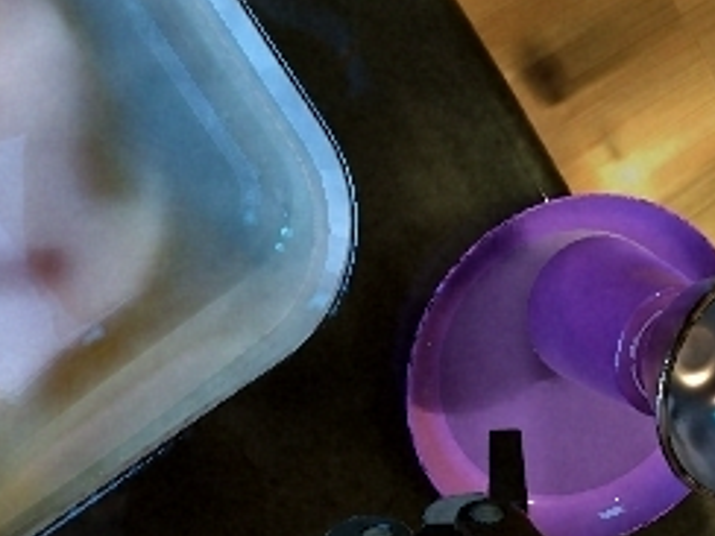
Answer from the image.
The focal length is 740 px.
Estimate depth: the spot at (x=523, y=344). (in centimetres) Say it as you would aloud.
thirty-seven centimetres

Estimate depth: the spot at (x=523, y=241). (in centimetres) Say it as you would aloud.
thirty-six centimetres

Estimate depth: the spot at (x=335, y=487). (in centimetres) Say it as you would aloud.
thirty-eight centimetres

